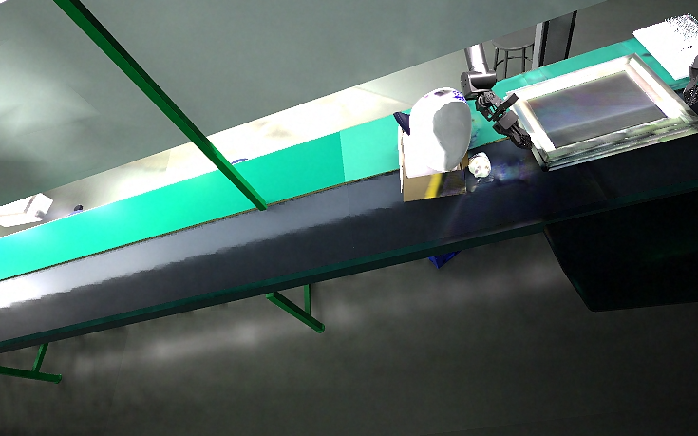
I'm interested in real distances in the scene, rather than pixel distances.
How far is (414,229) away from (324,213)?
1.426ft

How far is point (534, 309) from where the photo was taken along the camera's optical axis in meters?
1.873

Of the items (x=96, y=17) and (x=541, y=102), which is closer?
(x=96, y=17)

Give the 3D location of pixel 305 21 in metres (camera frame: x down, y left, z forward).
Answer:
(-0.592, 0.132, 1.114)

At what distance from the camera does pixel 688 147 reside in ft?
4.392

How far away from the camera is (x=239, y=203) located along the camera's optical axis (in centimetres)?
189.0

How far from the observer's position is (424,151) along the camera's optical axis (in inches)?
56.99

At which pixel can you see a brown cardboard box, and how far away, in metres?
(437, 188), 1.392 metres

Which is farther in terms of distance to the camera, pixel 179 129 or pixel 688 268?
pixel 179 129

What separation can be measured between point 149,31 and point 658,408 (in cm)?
235.3

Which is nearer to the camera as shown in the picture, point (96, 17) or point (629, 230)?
point (96, 17)

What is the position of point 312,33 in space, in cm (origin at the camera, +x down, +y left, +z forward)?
(-57.2, 11.2, 114.8)

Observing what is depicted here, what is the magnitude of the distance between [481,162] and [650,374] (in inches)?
46.57

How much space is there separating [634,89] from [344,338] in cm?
178.5

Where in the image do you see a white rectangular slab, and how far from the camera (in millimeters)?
(662, 49), 1542 millimeters

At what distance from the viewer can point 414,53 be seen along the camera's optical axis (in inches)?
48.75

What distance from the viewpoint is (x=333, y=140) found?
190.8 centimetres

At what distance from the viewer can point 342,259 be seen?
61.26 inches

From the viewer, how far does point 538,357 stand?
5.776 feet
